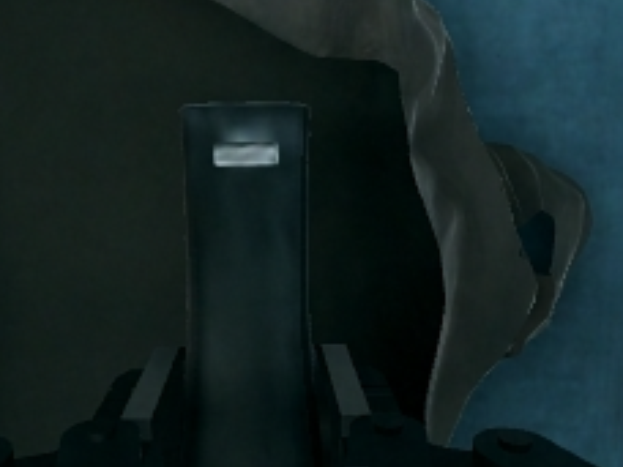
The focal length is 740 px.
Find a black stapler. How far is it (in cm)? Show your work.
Location: (233, 187)
Opposite edges: (186, 333), (311, 333)
Span in the image = 311 − 186 = 125 px
Physical span ≈ 2.3 cm
Distance = focal length × physical span / span in the image = 740 × 2.3 / 125 = 13.6 cm
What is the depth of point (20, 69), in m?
0.224
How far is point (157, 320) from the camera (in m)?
0.237
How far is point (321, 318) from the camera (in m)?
0.240
